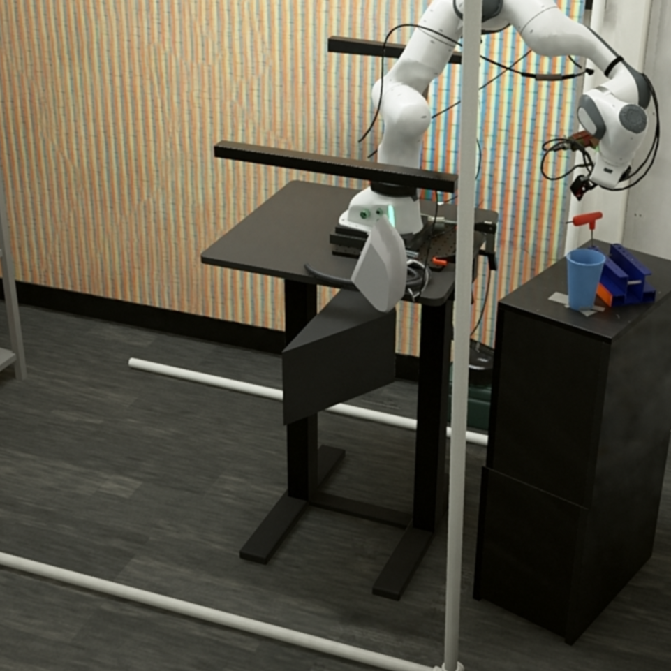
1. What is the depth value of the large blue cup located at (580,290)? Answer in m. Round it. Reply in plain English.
It's about 3.0 metres away.
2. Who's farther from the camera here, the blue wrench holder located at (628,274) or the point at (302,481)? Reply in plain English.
It's the point at (302,481).
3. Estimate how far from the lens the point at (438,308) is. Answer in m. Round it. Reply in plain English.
That's 3.4 metres.
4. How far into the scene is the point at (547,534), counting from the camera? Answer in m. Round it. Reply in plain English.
The point at (547,534) sits about 3.3 metres away.
